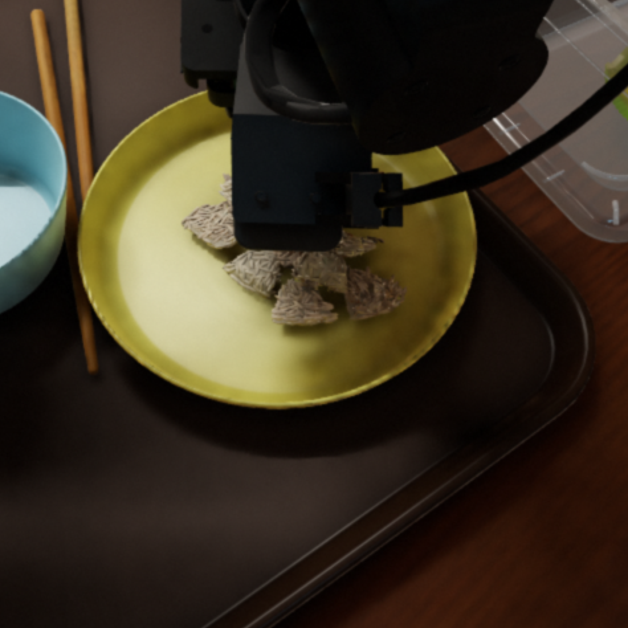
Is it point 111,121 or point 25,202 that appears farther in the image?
point 111,121

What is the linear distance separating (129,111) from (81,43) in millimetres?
56

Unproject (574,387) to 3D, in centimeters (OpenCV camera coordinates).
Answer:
(11.1, 3.1, 35.3)

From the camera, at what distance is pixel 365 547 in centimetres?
31.7

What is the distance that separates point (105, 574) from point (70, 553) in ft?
0.055

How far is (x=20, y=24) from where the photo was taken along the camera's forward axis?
1.558 ft

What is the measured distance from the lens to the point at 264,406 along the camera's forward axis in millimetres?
336

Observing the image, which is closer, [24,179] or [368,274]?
[368,274]

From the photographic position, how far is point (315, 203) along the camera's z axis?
308 millimetres

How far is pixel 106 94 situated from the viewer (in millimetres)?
450

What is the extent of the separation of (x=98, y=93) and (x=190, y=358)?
17.5cm

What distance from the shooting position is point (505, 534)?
342mm

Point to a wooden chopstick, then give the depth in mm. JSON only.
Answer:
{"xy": [80, 82], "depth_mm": 443}

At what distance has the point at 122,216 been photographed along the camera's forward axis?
40.4cm

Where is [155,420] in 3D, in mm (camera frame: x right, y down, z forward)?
(-68, 46, 357)

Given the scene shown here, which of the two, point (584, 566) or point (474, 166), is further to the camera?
point (474, 166)

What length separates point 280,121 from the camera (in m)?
0.304

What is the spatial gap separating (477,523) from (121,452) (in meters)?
0.152
